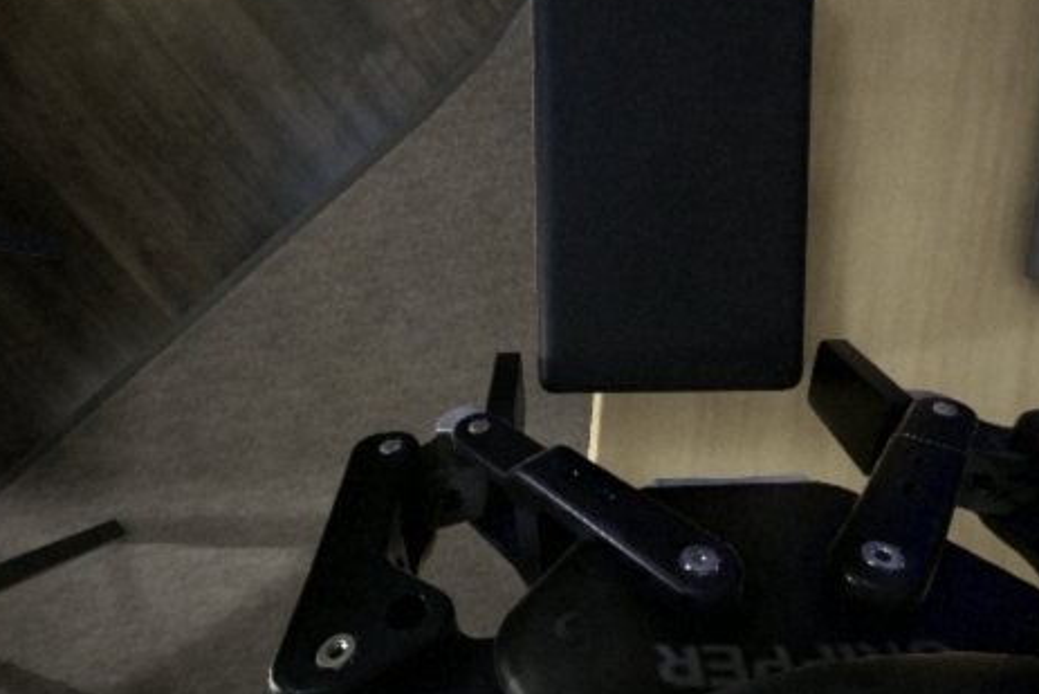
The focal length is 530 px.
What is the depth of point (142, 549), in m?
0.962
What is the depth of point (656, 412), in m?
0.194
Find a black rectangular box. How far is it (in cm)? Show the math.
Location: (627, 290)
Endpoints: (534, 126), (810, 126)
Apparent span = 810 - 534 = 276 px
Physical span ≈ 7.3 cm
Depth = focal length · physical span / apparent span = 530 · 7.3 / 276 = 14.0 cm
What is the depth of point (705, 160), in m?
0.140
